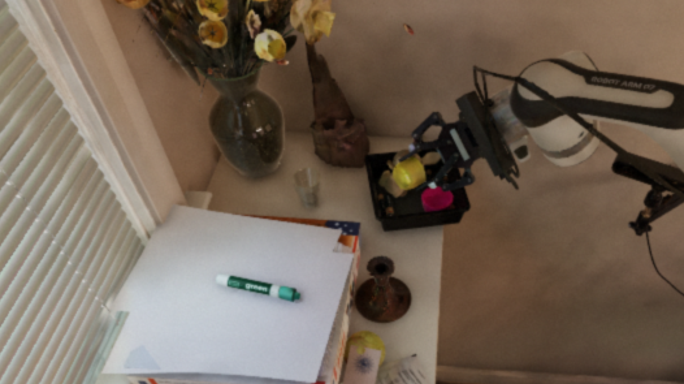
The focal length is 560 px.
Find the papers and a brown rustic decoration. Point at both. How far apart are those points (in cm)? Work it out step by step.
Papers: at (259, 339), depth ≈ 75.1 cm
Brown rustic decoration: at (334, 124), depth ≈ 105.2 cm
Difference across the image ≈ 37.2 cm
Depth difference = 105.2 − 75.1 = 30.1 cm
Straight-line distance = √(difference across the image² + depth difference²) = √(37.2² + 30.1²) = 47.9 cm
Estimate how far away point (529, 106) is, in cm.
77.6
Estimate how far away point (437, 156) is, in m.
1.080
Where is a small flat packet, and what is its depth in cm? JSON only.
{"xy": [406, 382], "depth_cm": 84.7}
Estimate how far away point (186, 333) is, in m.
0.756
